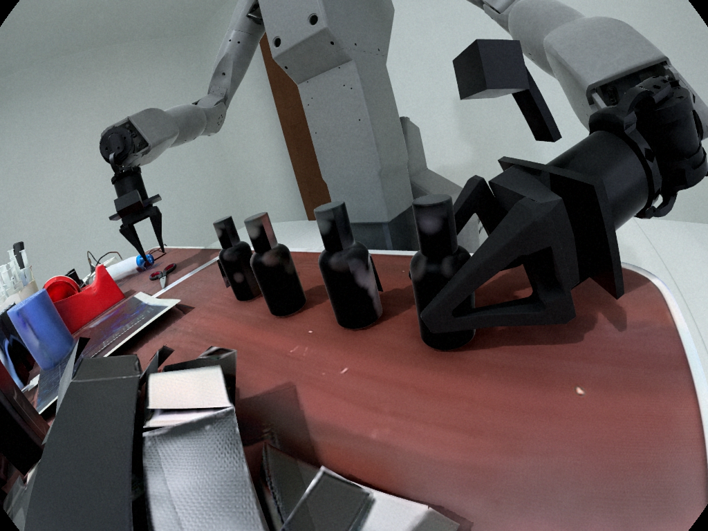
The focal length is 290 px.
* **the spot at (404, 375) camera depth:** 16 cm
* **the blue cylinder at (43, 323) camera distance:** 23 cm
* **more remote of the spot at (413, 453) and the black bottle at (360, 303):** The black bottle at (360, 303)
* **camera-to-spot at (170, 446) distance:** 8 cm
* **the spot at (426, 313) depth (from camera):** 14 cm
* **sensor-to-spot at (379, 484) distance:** 10 cm
